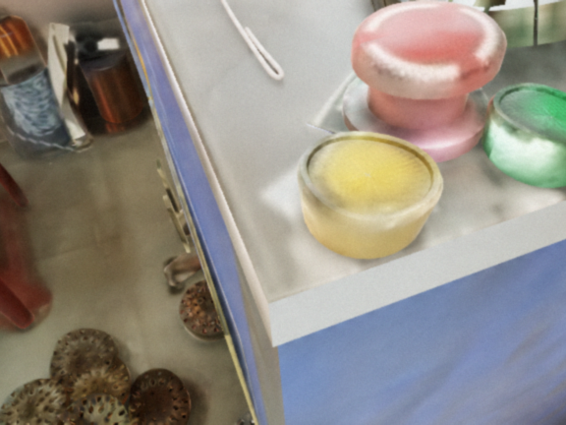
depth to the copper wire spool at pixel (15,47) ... 112.0 centimetres
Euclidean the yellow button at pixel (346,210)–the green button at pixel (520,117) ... 5.7 centimetres
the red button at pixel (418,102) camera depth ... 12.9 centimetres
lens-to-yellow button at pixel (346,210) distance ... 10.8 centimetres
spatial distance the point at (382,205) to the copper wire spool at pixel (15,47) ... 124.0 centimetres
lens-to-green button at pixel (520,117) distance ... 12.7 centimetres
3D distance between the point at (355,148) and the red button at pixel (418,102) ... 2.4 centimetres
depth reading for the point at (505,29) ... 14.3 centimetres
